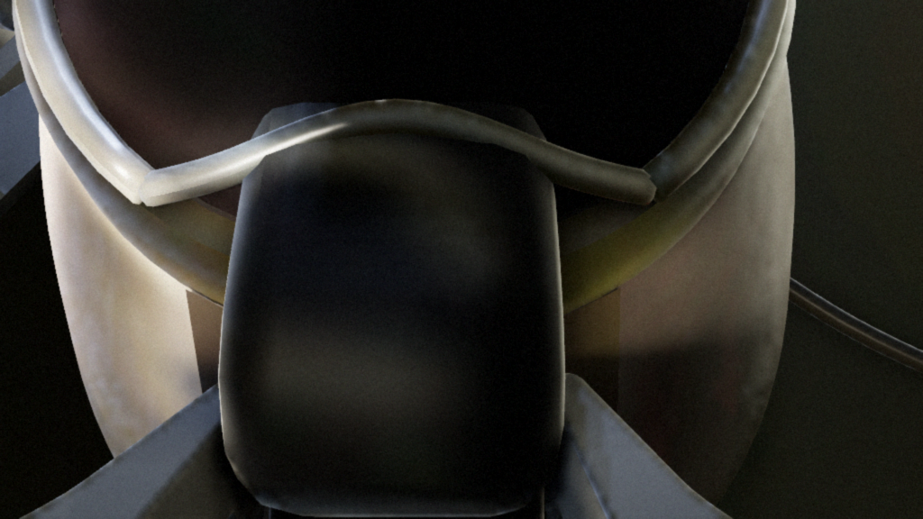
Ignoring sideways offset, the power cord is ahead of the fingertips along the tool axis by 20.2 cm.
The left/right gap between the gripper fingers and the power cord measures 11.4 cm to the right.
